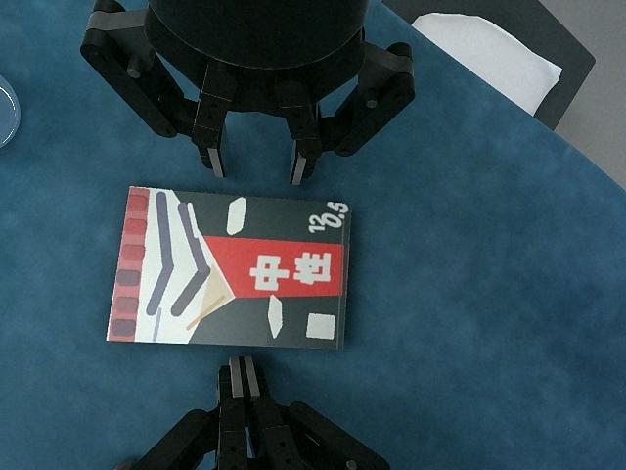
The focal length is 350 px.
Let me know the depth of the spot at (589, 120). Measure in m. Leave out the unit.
1.172
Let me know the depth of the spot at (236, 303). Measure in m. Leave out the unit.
0.223
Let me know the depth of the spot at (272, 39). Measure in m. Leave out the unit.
0.097
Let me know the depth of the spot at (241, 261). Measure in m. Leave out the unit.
0.225
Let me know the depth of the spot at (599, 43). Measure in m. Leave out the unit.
1.189
